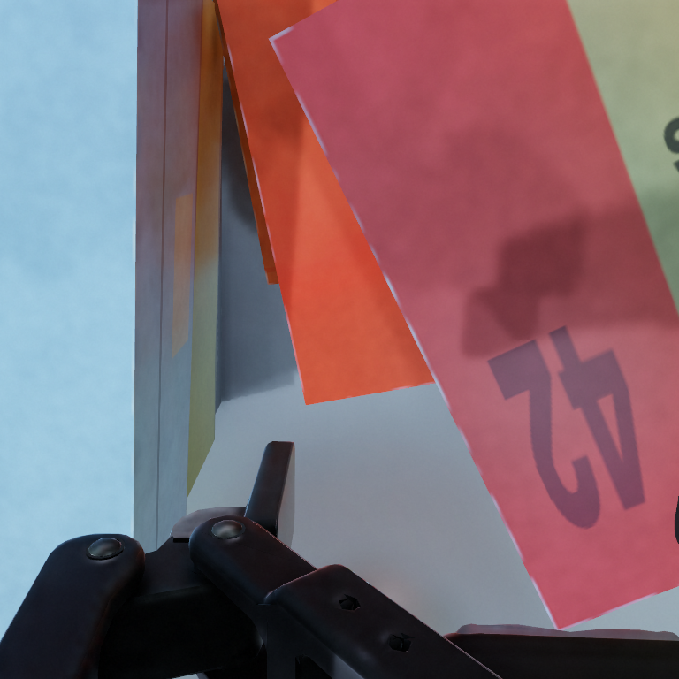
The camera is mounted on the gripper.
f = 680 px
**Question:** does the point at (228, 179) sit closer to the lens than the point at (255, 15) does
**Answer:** No

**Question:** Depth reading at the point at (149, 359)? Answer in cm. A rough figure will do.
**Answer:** 28 centimetres

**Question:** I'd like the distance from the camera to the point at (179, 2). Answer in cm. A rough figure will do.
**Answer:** 28 centimetres

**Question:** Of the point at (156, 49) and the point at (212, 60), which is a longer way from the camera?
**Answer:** The point at (212, 60)

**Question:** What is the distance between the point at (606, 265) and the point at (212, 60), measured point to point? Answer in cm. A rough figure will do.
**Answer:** 28 centimetres

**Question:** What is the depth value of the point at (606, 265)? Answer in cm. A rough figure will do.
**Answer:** 21 centimetres

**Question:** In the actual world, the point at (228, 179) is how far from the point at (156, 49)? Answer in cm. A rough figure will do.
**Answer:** 30 centimetres

